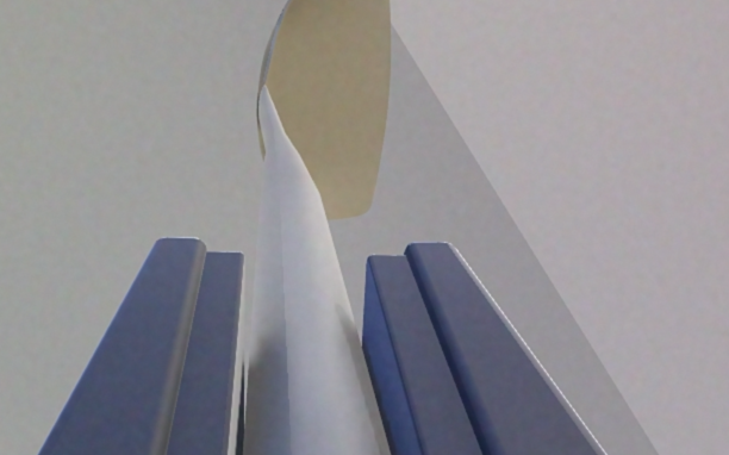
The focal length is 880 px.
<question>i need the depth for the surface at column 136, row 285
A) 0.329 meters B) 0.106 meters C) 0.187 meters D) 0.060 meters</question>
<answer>D</answer>
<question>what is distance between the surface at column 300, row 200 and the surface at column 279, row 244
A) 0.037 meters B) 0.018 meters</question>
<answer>B</answer>
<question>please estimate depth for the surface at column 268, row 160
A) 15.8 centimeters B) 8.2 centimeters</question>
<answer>A</answer>
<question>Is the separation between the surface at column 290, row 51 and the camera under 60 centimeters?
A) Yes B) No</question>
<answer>A</answer>
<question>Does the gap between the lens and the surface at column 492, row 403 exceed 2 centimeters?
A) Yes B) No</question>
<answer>A</answer>
